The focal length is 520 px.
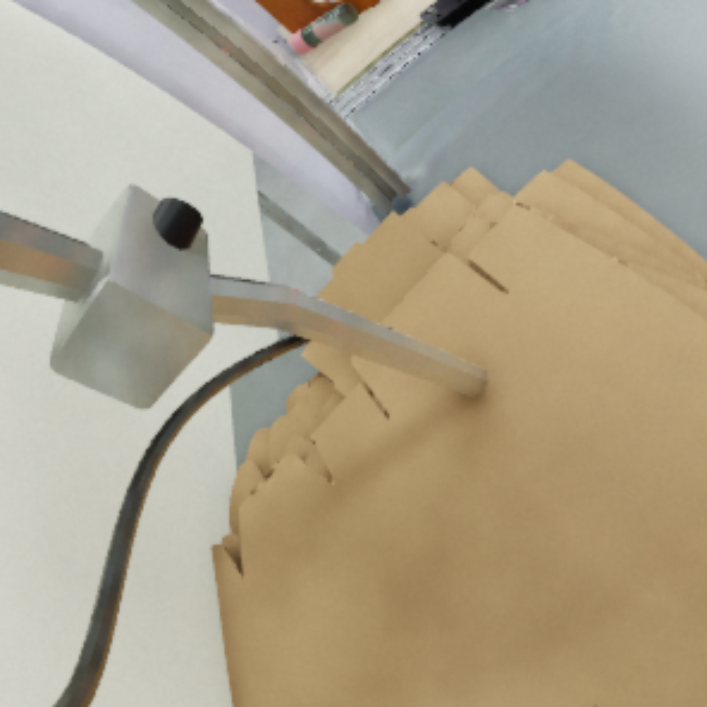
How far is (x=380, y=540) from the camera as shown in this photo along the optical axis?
0.24 meters

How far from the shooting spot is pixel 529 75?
378 millimetres

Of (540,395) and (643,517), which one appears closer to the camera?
(643,517)

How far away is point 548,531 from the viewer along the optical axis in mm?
190

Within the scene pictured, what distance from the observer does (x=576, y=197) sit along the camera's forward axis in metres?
0.28

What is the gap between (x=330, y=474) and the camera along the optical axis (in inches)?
11.44

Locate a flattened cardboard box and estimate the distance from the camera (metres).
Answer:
(612, 462), 0.185 metres

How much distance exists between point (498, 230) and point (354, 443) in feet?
0.47

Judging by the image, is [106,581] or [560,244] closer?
[106,581]

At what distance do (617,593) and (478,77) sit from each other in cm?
43.5

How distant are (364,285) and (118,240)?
0.678 ft

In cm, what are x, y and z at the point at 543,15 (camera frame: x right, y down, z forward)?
(17.7, -33.5, 40.8)

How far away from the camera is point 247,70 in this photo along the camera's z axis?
31.5 centimetres

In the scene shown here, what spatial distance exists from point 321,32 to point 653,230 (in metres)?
0.74

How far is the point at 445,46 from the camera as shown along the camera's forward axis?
1.629 ft

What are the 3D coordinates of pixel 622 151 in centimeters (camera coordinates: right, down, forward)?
(16.7, -13.2, 28.0)

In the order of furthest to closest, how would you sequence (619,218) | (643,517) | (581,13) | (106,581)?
(581,13) → (619,218) → (643,517) → (106,581)

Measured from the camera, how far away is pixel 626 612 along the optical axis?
0.502 feet
